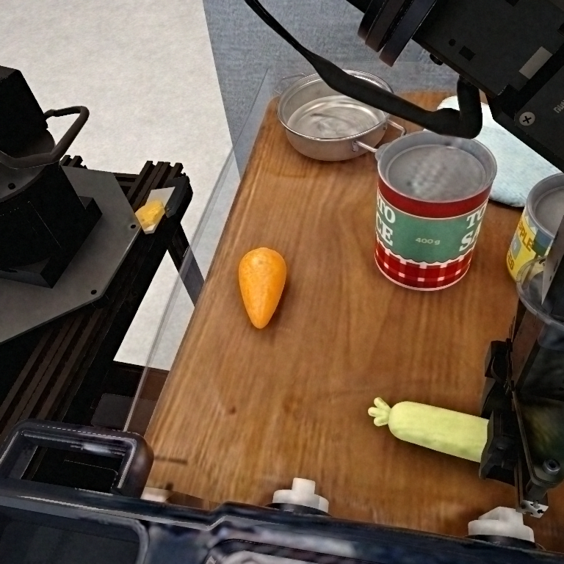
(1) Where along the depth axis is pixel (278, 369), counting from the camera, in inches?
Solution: approx. 12.4 inches
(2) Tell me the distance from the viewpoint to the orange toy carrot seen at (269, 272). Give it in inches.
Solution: approx. 12.8 inches
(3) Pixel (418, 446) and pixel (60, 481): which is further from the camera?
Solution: pixel (60, 481)
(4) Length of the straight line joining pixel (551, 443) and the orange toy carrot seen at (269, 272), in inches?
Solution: approx. 7.4 inches
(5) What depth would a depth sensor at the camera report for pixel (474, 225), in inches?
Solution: approx. 11.6 inches
